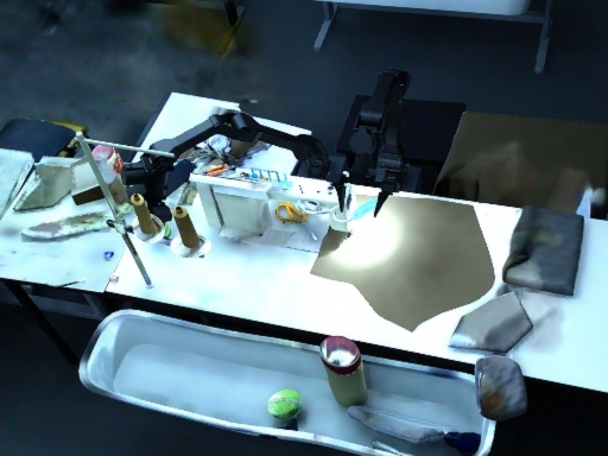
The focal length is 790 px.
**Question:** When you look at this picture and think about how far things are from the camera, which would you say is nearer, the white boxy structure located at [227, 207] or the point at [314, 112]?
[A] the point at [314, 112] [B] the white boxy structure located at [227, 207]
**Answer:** B

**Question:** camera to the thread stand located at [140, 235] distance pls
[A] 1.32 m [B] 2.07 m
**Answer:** B

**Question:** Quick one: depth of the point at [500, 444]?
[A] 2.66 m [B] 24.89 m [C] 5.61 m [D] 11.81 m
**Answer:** A

